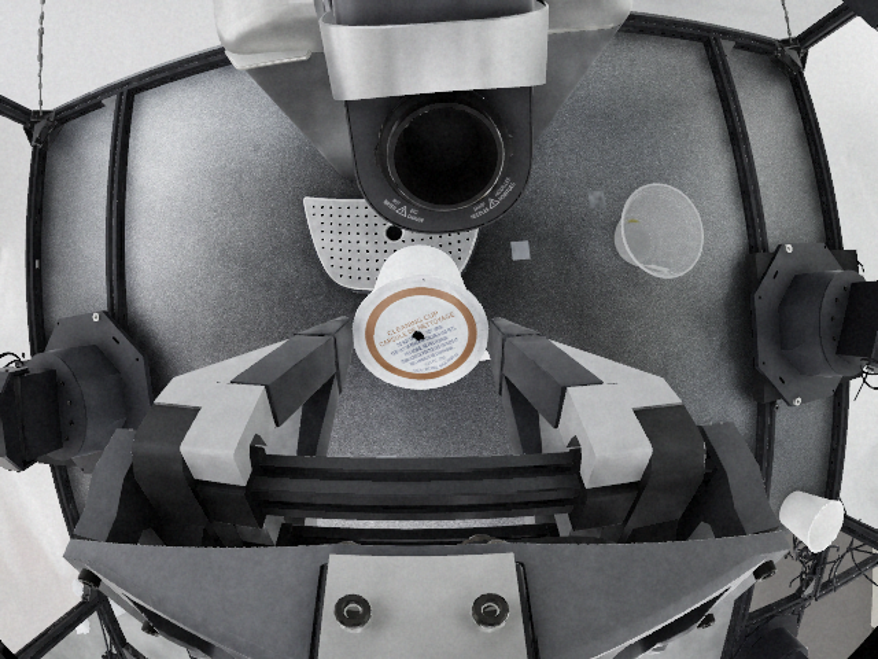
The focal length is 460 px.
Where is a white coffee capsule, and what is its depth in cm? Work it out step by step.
Pixel: (399, 342)
Edges: (381, 269), (451, 382)
Size in the image = √((451 - 381)² + (382 - 269)²) = 133 px
True size ≈ 5.4 cm
Depth = focal length × true size / size in the image = 460 × 5.4 / 133 = 18.7 cm
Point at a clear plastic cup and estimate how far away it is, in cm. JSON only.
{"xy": [666, 218], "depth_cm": 45.3}
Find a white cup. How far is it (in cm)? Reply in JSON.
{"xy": [807, 515], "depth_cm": 43.3}
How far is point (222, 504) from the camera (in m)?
0.082
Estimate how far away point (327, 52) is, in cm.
16.1
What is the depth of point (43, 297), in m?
0.484
